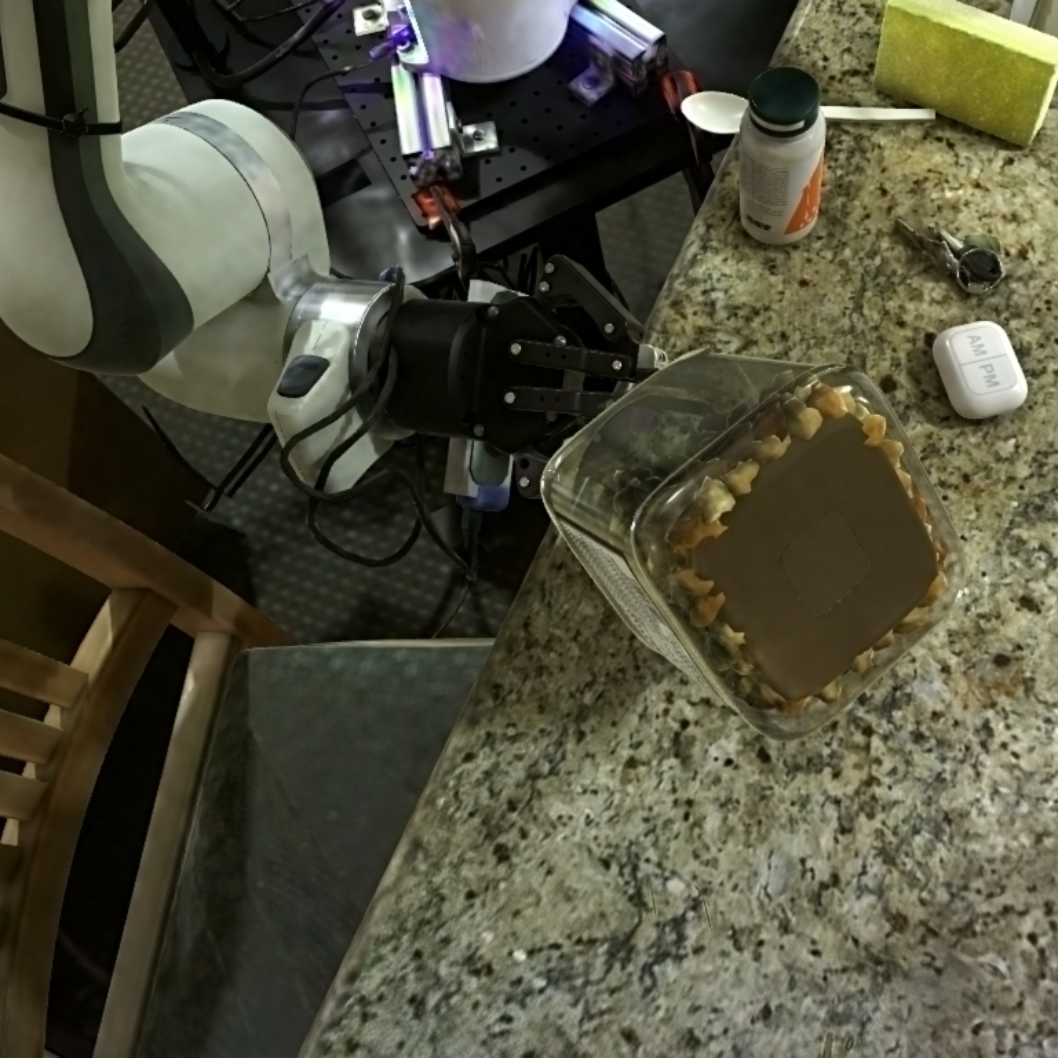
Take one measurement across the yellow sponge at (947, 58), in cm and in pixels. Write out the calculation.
Actual size ≈ 11.6 cm
Edge pixels: (881, 34), (1052, 96)
Apparent size = √((1052 - 881)² + (96 - 34)²) = 182 px
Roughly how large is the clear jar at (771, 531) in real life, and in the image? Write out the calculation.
Actual size ≈ 17.1 cm
Edge pixels: (653, 373), (880, 676)
Apparent size = √((880 - 653)² + (676 - 373)²) = 379 px
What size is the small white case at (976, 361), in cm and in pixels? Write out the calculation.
Actual size ≈ 5.8 cm
Edge pixels: (962, 325), (997, 414)
Apparent size = √((997 - 962)² + (414 - 325)²) = 96 px
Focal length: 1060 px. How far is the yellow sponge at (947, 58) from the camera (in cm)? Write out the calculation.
Distance = focal length · actual size / apparent size = 1060 · 11.6 / 182 = 67.6 cm
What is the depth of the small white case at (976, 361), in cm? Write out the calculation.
Distance = focal length · actual size / apparent size = 1060 · 5.8 / 96 = 64.0 cm
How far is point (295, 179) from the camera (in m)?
0.57
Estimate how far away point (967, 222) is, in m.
0.68
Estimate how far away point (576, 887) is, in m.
0.54
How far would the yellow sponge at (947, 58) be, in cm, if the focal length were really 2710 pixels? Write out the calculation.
Distance = focal length · actual size / apparent size = 2710 · 11.6 / 182 = 172.7 cm
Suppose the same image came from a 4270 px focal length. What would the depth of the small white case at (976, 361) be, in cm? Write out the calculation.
Distance = focal length · actual size / apparent size = 4270 · 5.8 / 96 = 258.0 cm
